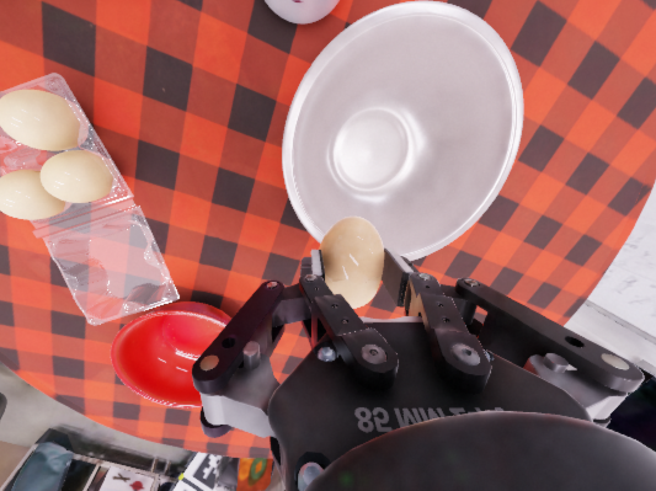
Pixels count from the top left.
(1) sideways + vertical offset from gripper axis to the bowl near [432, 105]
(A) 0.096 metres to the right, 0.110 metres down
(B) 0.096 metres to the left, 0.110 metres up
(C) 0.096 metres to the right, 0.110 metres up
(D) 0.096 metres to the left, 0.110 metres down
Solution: C
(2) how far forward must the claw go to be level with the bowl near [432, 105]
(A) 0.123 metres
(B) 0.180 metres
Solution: A
